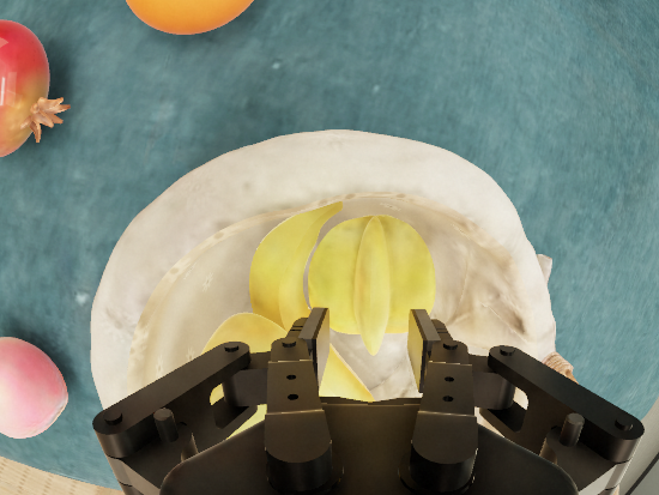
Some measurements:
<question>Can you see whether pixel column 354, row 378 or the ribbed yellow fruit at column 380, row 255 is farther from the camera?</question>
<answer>pixel column 354, row 378</answer>
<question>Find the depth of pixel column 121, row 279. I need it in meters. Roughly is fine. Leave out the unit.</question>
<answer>0.09</answer>
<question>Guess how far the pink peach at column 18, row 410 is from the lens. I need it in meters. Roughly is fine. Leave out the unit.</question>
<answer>0.15</answer>
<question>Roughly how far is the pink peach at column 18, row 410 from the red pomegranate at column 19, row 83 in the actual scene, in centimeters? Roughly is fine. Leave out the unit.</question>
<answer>20</answer>
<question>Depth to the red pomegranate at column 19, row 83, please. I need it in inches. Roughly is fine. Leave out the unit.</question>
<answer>5</answer>
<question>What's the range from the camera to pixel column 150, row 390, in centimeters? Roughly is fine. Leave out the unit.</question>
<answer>8</answer>
